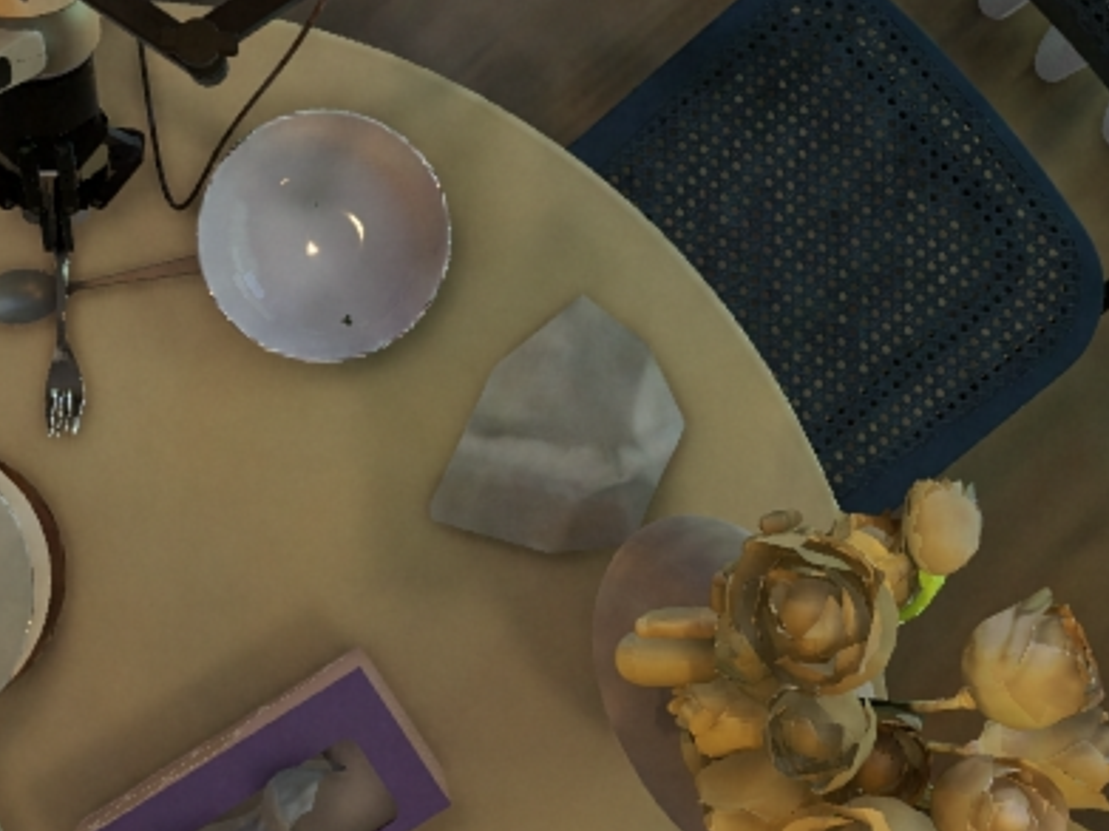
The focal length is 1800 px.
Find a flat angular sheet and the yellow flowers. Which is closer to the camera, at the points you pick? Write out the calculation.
Flat angular sheet: pixel (560, 472), depth ≈ 126.5 cm
Yellow flowers: pixel (804, 631), depth ≈ 64.8 cm
Compare the depths: 64.8 < 126.5
Answer: yellow flowers
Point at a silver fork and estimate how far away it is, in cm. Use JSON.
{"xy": [66, 375], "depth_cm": 128.9}
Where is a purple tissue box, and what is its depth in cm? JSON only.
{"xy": [225, 809], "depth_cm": 114.0}
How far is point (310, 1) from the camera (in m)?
2.120
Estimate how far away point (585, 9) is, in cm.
212.6
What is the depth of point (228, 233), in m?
1.285
